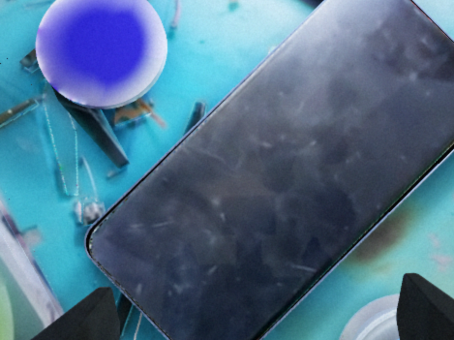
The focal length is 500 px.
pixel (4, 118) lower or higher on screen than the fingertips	higher
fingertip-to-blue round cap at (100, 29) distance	129 millimeters
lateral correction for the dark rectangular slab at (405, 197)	57 millimeters to the right
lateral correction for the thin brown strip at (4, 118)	left
